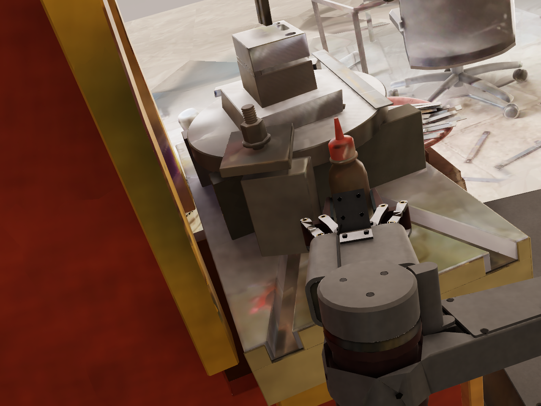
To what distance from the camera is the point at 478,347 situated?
0.803 ft

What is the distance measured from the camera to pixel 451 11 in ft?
6.800

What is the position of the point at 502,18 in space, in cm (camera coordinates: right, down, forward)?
(92.7, -73.5, 209.3)

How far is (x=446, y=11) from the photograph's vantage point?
2074 millimetres

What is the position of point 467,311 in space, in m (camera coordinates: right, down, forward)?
(0.099, 0.054, 0.263)

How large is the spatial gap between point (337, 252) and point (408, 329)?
0.181 meters

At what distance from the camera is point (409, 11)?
2073mm

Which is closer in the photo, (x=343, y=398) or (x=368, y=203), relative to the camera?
(x=343, y=398)

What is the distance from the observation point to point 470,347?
0.799 feet

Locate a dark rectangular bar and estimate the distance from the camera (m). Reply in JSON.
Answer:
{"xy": [263, 14], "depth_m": 0.615}

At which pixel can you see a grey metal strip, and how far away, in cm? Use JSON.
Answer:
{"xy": [370, 94], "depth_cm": 64.1}

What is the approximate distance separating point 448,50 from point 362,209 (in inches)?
76.90

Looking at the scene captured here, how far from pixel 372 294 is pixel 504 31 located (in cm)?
222.3

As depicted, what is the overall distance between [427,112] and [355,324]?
119.1cm

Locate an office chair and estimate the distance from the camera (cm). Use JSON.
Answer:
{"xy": [456, 43], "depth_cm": 215.7}

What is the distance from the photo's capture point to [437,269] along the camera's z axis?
245mm

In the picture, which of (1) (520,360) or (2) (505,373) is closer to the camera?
(1) (520,360)

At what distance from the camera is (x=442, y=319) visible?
254 mm

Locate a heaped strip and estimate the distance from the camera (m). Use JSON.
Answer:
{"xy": [450, 122], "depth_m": 1.247}

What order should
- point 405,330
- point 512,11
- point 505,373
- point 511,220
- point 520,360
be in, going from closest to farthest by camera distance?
point 405,330, point 520,360, point 505,373, point 511,220, point 512,11

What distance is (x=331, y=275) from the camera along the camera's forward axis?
0.839ft
